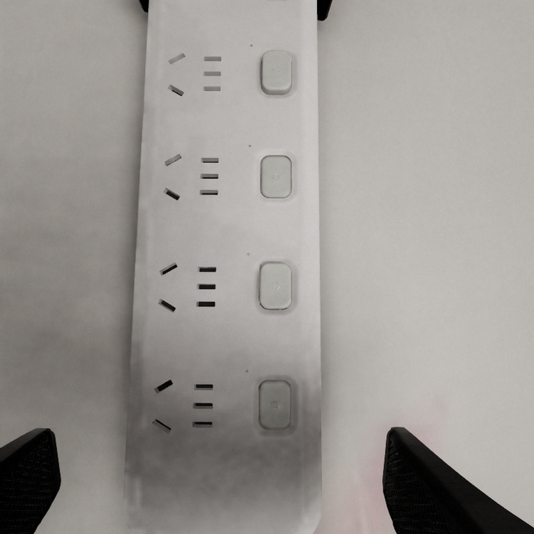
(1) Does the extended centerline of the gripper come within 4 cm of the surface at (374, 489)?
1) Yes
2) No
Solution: 2
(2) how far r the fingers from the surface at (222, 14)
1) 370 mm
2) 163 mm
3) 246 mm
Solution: 2
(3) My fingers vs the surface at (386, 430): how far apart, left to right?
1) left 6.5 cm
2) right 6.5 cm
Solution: 2
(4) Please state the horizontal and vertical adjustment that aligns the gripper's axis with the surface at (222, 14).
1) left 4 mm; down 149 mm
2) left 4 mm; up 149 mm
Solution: 2
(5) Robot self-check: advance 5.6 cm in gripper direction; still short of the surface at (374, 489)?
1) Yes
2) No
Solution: 2
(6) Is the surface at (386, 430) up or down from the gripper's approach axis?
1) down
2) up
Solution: 1
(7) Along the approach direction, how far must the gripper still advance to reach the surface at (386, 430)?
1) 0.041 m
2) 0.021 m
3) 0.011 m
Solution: 1
